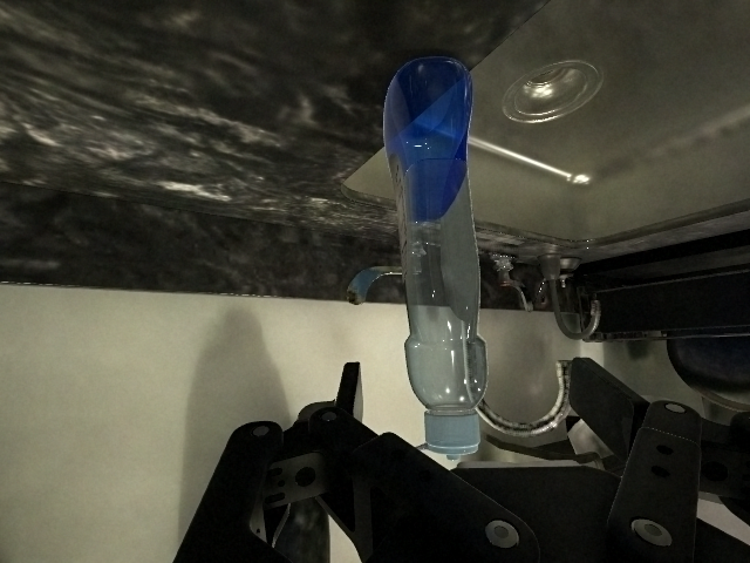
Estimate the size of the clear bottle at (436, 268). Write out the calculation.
Real span ~ 20.7 cm
Endpoints: (425, 57), (444, 415)
Apparent span = sqrt((444 - 425)**2 + (415 - 57)**2) = 359 px
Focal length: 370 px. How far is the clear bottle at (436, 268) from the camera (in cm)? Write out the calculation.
Distance = focal length * real span / apparent span = 370 * 20.7 / 359 = 21.3 cm
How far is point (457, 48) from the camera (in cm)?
22.0
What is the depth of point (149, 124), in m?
0.28
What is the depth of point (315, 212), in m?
0.47
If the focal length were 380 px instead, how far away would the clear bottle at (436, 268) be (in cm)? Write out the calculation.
Distance = focal length * real span / apparent span = 380 * 20.7 / 359 = 21.9 cm
